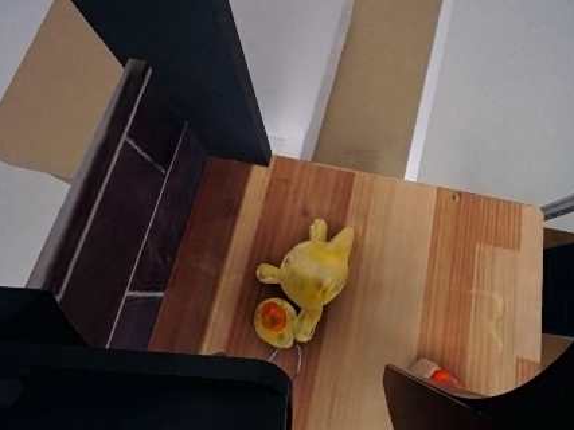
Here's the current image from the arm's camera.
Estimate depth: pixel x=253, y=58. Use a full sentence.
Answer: The estimated depth of pixel x=253, y=58 from the camera is 28.2 cm.
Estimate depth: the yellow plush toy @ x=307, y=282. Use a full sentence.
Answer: The estimated depth of the yellow plush toy @ x=307, y=282 from the camera is 17.8 cm.
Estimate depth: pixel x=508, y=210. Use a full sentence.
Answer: The estimated depth of pixel x=508, y=210 from the camera is 21.9 cm.
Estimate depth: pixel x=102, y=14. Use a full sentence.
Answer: The estimated depth of pixel x=102, y=14 from the camera is 12.5 cm.
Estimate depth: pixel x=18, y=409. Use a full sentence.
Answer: The estimated depth of pixel x=18, y=409 from the camera is 3.4 cm.
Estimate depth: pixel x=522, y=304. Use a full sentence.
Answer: The estimated depth of pixel x=522, y=304 from the camera is 20.2 cm.
